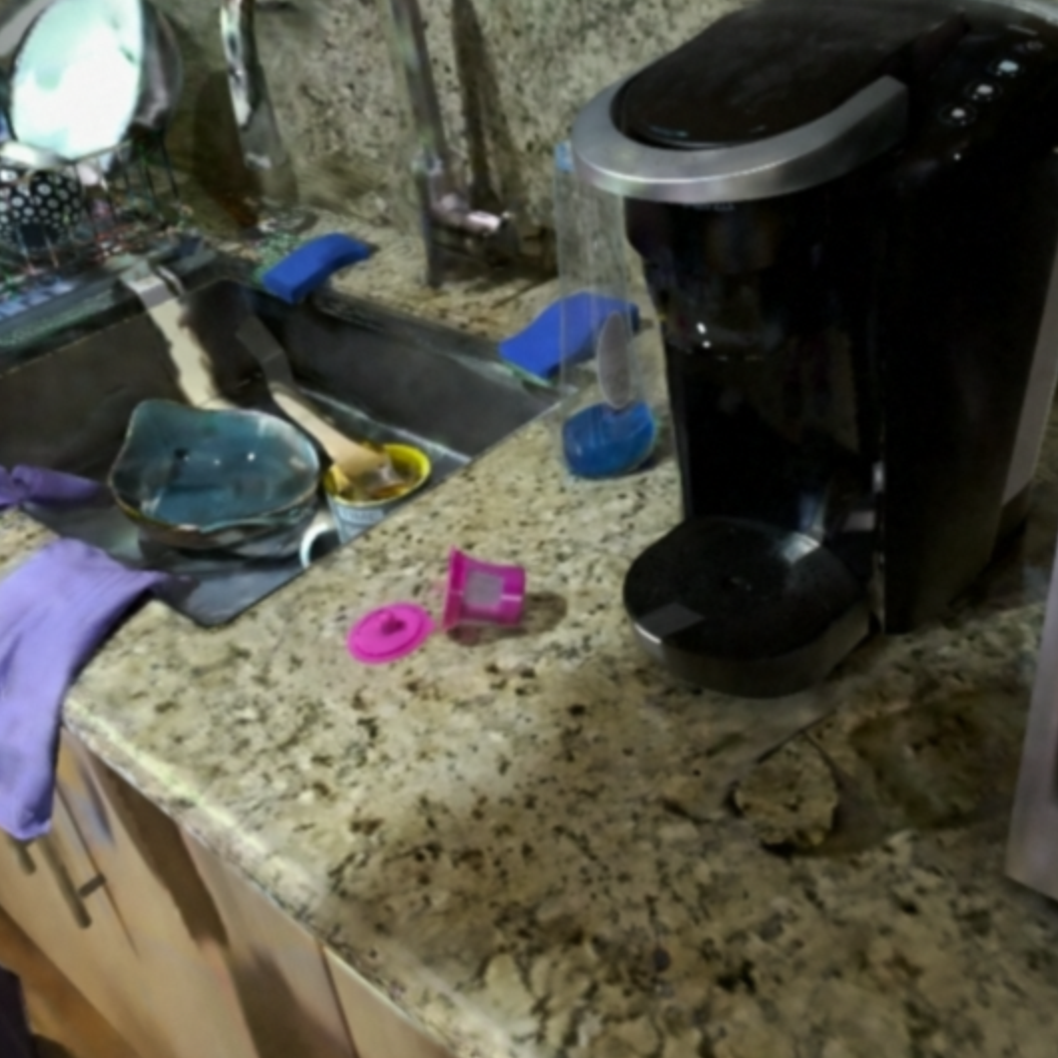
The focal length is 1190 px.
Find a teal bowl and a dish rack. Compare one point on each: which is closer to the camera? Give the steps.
Teal bowl: pixel (188, 472), depth ≈ 112.2 cm
Dish rack: pixel (104, 242), depth ≈ 129.9 cm
Comparison: 112.2 < 129.9
Answer: teal bowl
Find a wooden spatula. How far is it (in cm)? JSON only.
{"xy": [356, 452], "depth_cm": 97.4}
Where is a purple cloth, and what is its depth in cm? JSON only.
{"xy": [66, 605], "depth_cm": 74.0}
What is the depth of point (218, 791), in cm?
60.7
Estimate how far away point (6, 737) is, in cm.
68.9
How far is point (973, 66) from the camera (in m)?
0.521
